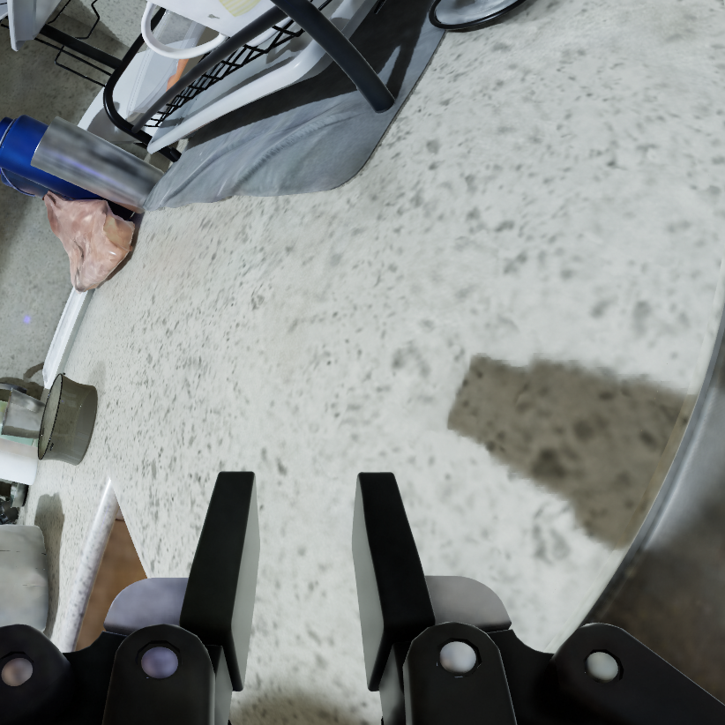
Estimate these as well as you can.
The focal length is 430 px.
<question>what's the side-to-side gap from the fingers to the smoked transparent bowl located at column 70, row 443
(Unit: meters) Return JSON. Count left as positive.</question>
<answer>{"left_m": 0.249}</answer>
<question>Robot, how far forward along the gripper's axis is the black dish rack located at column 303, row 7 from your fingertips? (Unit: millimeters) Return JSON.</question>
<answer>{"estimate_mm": 142}</answer>
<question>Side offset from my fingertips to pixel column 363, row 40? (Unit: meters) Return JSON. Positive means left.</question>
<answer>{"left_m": -0.046}</answer>
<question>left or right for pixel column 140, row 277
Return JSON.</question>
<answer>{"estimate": "left"}</answer>
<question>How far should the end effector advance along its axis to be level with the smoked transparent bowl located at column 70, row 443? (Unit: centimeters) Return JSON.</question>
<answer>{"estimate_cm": 27.9}</answer>
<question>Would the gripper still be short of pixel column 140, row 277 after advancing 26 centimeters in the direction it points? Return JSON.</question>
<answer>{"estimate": true}</answer>
